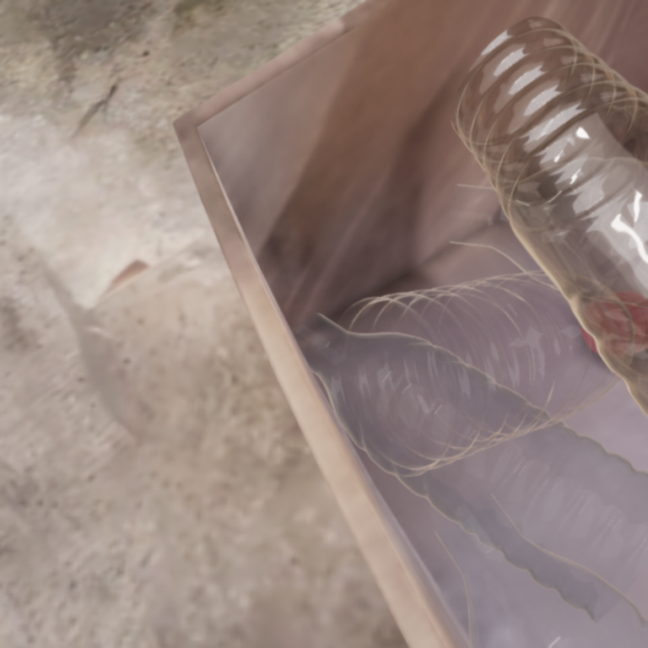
Q: What's the additional depth of the spot at 65,500 compared with the bottle at 497,386?
A: 138 mm
Q: Distance between the bottle at 497,386 and the spot at 641,45 please
A: 192 mm
Q: Is the spot at 11,242 farther from the camera than the spot at 416,534?
A: Yes
Q: What's the depth of the spot at 641,45 in this frame?
A: 304 mm
Q: distance from camera to the spot at 173,439?
A: 358 mm
Q: camera to the spot at 413,37 distance pls
A: 226 mm
Q: What's the z-distance of the spot at 288,389 from the camera?
A: 163 mm
